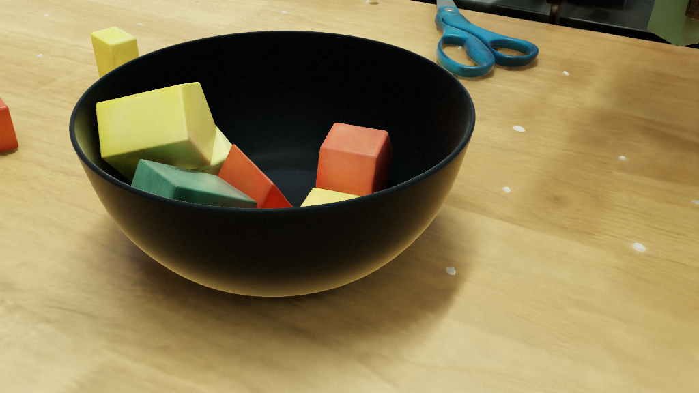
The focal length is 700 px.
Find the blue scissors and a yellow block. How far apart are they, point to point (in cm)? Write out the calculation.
Blue scissors: at (456, 22), depth ≈ 56.0 cm
Yellow block: at (141, 134), depth ≈ 30.1 cm
Gap across the image ≈ 20.8 cm
Depth gap = 56.0 - 30.1 = 25.9 cm
Distance = √(gap across the image² + depth gap²) = √(20.8² + 25.9²) = 33.2 cm
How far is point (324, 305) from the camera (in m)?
0.29
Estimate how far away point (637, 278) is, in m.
0.31
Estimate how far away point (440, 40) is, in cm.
52.7
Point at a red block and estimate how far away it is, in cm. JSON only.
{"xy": [368, 159], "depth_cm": 32.2}
